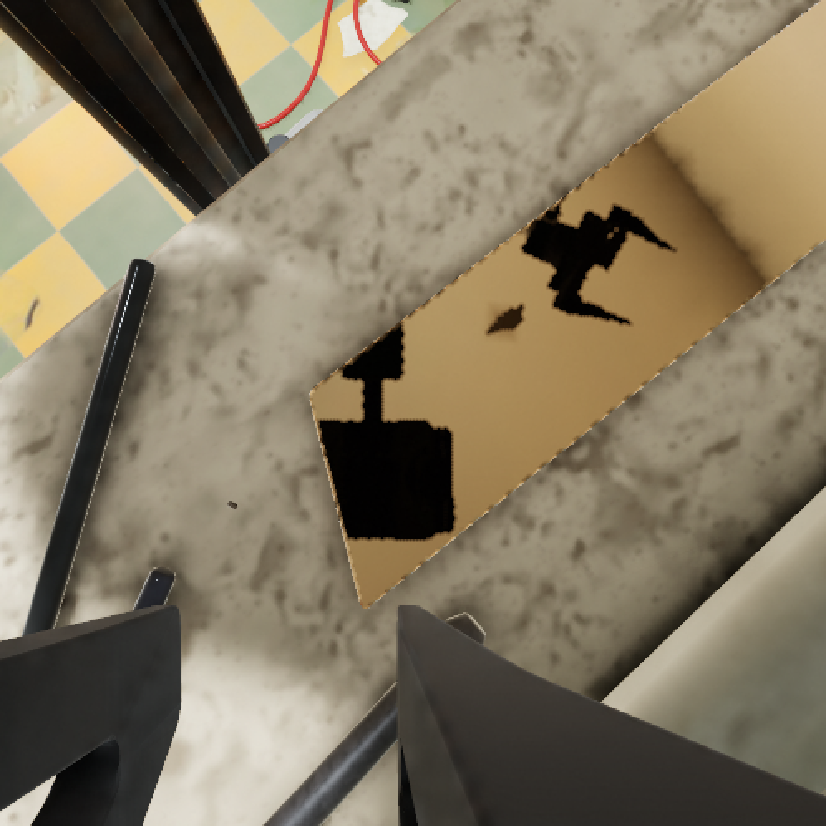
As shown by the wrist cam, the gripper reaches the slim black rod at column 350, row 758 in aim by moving down.
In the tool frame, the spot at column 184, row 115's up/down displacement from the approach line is 19.7 cm up.
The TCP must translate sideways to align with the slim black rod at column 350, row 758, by 0.2 cm right.
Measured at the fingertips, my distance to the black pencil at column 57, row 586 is 12.0 cm.
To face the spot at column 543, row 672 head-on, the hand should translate 5.7 cm right and 5.8 cm down.
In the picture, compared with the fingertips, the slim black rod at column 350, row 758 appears lower.
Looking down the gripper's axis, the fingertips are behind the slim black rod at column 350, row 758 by 7.2 cm.
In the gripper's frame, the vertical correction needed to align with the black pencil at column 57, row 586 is 3.2 cm down.
